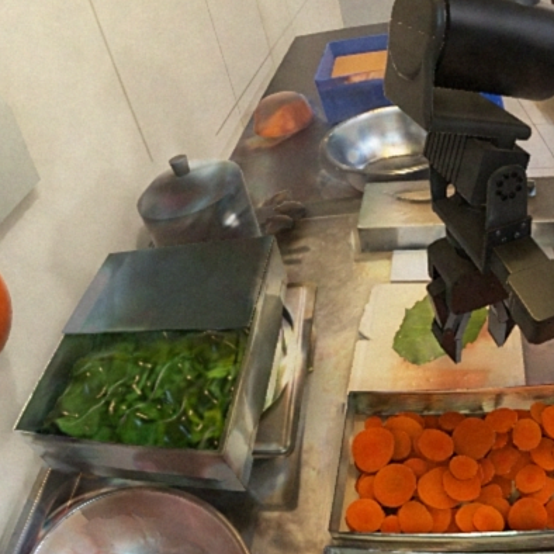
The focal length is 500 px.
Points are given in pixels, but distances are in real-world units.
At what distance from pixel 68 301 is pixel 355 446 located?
1.390 feet

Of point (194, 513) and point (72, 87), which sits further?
point (72, 87)

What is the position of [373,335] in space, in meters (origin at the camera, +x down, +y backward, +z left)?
(0.077, -0.644, -0.126)

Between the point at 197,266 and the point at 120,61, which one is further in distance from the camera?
the point at 120,61

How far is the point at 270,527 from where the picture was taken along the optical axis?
1.584 ft

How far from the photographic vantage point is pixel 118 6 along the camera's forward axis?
2.573 ft

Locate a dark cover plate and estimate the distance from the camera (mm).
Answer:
(148, 288), 595 mm

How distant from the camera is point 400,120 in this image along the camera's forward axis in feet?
3.517

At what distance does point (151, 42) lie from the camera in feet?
2.956

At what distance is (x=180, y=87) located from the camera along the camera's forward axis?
102.6 cm

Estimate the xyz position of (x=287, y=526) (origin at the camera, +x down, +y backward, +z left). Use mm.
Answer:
(262, -480, -10)

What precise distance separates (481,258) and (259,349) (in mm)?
260

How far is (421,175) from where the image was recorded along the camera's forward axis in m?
0.871

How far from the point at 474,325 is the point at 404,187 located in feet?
0.975

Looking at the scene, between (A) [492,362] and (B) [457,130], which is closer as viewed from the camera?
(B) [457,130]

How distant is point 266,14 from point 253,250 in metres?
1.527

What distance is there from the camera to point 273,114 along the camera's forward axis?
1.306 metres

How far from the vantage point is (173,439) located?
470 millimetres
